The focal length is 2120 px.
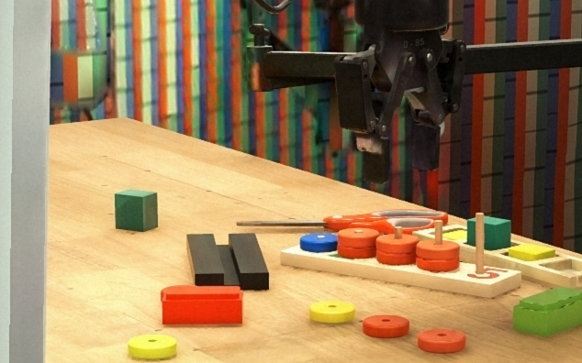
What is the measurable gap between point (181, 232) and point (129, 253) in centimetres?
9.6

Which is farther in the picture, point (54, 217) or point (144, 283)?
point (54, 217)

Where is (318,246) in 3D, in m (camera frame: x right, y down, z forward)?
(0.024, 0.057, 1.859)

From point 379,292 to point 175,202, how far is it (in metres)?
0.420

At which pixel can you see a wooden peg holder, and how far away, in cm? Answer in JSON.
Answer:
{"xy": [473, 284], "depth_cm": 175.9}

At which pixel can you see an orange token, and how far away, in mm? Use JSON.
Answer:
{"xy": [427, 250], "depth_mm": 1789}

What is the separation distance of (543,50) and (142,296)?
0.783 meters

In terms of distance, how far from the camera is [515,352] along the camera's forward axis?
1.596 m

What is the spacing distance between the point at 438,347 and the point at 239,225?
45.6cm

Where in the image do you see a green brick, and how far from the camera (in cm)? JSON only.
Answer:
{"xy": [554, 304], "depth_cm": 164.5}

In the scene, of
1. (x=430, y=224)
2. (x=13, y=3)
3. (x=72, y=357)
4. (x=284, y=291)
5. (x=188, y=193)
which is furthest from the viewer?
(x=188, y=193)

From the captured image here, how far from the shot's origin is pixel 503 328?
5.455 feet

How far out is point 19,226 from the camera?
1167 mm

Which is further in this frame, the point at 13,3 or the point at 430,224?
the point at 430,224

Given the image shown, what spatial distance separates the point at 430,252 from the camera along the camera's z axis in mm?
1788

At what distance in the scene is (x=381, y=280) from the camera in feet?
5.957

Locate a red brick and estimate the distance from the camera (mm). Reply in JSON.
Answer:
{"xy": [228, 311], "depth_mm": 1675}

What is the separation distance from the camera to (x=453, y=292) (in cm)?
177.4

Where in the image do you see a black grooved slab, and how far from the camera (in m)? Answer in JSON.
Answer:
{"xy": [245, 265], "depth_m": 1.807}

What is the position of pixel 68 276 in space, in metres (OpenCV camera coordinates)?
(-0.193, 0.083, 1.838)

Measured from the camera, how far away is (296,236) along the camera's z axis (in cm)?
198.8

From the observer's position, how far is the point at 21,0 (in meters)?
1.141
